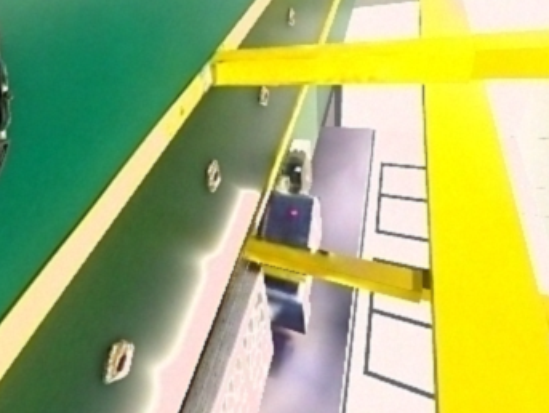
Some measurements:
the surface at <464, 327> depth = 0.678 m
the surface at <48, 31> to the surface at <498, 276> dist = 0.728 m
closer to viewer the surface at <82, 391> vs the surface at <148, 207> = the surface at <82, 391>
the surface at <396, 69> observed depth = 0.470 m
camera range to the surface at <498, 276> = 0.734 m
deeper object, the surface at <48, 31> vs the surface at <447, 210> = the surface at <447, 210>
